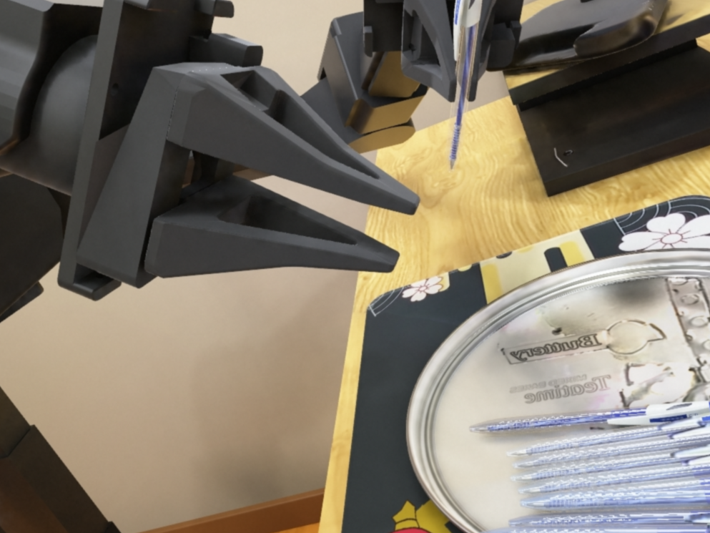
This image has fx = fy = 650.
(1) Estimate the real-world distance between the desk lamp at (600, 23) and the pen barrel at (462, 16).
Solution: 0.299 metres or so.
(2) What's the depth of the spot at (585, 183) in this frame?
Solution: Somewhere near 0.635 metres.
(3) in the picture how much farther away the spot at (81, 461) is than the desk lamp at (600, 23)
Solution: The spot at (81, 461) sits 0.903 metres further back.
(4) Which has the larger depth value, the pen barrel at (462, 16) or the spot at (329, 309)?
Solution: I think the spot at (329, 309).
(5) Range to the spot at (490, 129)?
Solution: Looks like 0.897 metres.
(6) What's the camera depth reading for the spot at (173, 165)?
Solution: That's 0.199 metres.
